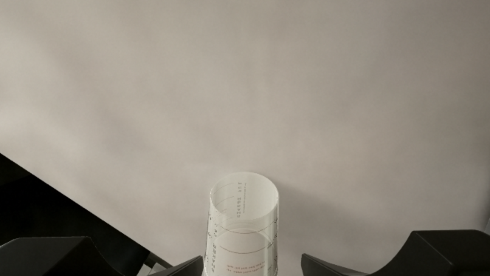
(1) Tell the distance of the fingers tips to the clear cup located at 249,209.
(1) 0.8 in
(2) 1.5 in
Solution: 2
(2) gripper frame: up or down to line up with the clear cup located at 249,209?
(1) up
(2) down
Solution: 1
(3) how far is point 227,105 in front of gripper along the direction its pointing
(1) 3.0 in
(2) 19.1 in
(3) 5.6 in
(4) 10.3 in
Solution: 1
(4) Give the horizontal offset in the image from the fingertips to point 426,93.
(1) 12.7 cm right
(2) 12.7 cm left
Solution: 1
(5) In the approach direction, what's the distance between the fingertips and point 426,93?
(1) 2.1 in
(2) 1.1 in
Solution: 2
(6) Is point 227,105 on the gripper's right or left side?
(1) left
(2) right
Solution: 1
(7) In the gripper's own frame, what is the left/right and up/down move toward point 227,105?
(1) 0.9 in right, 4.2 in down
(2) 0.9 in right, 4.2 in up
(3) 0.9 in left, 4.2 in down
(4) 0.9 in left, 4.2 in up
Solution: 4
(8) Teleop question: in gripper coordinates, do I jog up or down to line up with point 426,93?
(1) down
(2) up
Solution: 2
